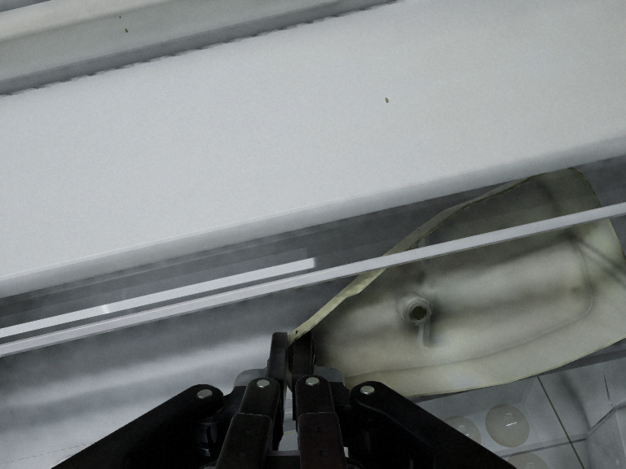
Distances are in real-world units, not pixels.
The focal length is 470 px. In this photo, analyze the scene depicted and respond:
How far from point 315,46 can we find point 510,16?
2.79 inches

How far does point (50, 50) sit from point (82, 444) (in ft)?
0.580

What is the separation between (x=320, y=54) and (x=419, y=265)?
99 mm

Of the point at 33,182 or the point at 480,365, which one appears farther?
the point at 480,365

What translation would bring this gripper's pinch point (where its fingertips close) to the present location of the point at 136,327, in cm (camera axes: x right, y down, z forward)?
(-8.8, -0.2, 4.6)

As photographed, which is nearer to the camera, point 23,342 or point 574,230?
point 23,342

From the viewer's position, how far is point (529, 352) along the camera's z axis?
7.94 inches

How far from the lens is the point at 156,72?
175 millimetres

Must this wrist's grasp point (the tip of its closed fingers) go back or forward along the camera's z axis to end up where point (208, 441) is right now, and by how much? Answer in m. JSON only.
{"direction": "back", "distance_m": 0.056}

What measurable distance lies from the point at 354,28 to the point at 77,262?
0.126m

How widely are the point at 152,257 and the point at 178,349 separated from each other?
0.113 metres

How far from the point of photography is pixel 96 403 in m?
0.235

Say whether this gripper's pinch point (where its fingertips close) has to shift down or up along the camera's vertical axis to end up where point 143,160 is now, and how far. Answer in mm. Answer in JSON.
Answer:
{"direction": "up", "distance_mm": 78}

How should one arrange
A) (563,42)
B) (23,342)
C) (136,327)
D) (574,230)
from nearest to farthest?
(23,342)
(563,42)
(574,230)
(136,327)

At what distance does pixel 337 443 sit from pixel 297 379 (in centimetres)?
4.6

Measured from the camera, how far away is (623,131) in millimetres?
143

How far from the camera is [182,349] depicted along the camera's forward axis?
0.803ft

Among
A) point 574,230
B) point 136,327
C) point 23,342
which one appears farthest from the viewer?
point 136,327

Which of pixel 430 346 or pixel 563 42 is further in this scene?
pixel 430 346

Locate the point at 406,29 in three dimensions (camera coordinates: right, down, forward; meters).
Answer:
(0.034, -0.075, 0.171)

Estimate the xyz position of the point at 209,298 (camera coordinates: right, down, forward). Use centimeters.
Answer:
(-3.0, 1.8, 13.4)

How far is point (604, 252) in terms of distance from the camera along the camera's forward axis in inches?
7.57

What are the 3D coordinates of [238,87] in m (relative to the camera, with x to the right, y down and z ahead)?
(-0.027, -0.053, 0.169)

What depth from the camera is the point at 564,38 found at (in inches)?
6.40

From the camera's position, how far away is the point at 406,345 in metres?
0.212

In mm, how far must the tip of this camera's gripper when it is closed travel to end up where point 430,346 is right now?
62

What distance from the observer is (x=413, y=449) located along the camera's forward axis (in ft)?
0.456
